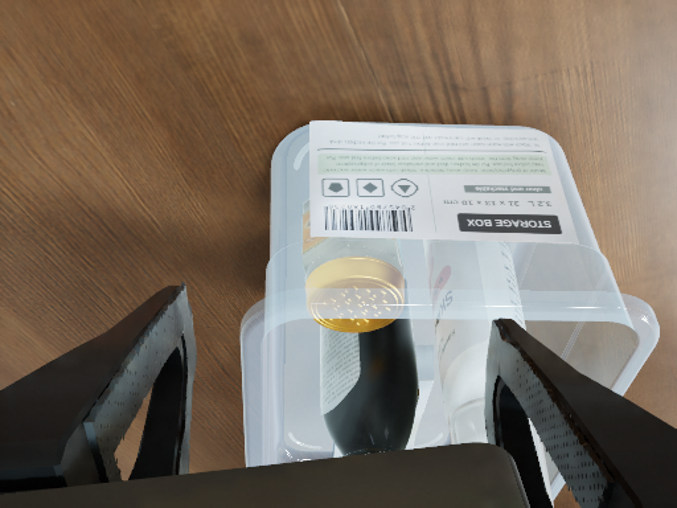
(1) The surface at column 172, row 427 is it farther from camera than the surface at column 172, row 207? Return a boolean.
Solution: false
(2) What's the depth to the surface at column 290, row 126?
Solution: 0.314 m
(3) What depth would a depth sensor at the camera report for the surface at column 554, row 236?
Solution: 0.271 m
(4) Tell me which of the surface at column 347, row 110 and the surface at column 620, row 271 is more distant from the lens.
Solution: the surface at column 620, row 271
